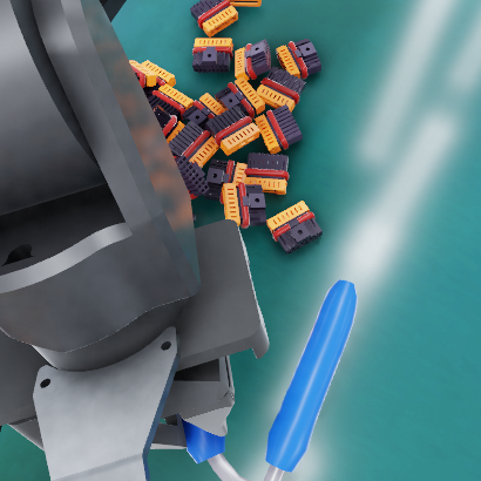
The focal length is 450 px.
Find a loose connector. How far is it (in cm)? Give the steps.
Pixel: (252, 66)
Opposite edges: (234, 66), (269, 56)
Apparent size = sqrt((269 - 234)^2 + (66 - 56)^2) = 36 px
Physical size ≈ 3.2 cm
Depth = focal length * physical size / apparent size = 450 * 3.2 / 36 = 40.0 cm
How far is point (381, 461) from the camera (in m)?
0.30
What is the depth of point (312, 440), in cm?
30.8
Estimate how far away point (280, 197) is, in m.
0.37
